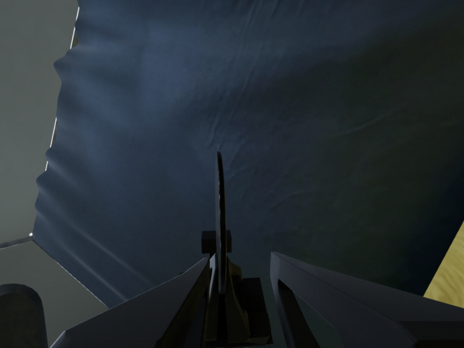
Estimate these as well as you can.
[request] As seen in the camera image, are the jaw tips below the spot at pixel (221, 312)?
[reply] No
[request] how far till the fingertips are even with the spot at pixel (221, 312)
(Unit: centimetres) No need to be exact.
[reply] 10
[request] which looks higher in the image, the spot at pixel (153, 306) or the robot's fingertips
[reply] The robot's fingertips
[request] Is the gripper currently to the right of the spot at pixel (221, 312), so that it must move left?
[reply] Yes
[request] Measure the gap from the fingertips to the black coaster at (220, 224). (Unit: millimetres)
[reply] 25
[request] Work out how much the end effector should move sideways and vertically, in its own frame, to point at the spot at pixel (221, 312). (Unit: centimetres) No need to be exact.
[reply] 1 left / 12 down
